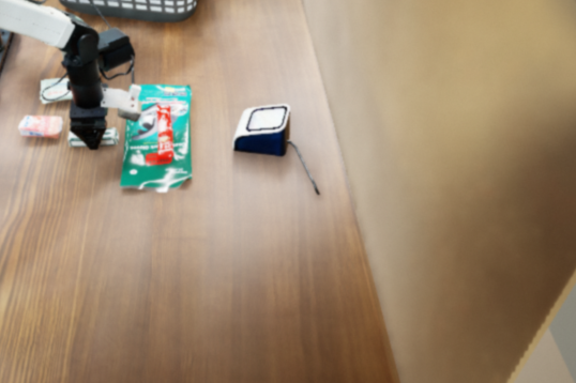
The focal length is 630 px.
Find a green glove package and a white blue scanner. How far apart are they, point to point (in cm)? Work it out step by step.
Green glove package: at (144, 136), depth: about 134.0 cm
White blue scanner: at (264, 124), depth: about 136.3 cm
Offset across the image: about 25.5 cm
Depth offset = 136.3 - 134.0 = 2.3 cm
Total distance = sqrt(offset across the image^2 + depth offset^2) = sqrt(25.5^2 + 2.3^2) = 25.6 cm
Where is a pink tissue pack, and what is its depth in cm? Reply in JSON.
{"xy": [30, 128], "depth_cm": 129.5}
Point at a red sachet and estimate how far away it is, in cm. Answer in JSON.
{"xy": [164, 139], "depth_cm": 132.4}
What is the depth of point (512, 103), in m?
0.60
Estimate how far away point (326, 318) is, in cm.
109.4
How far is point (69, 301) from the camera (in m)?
1.06
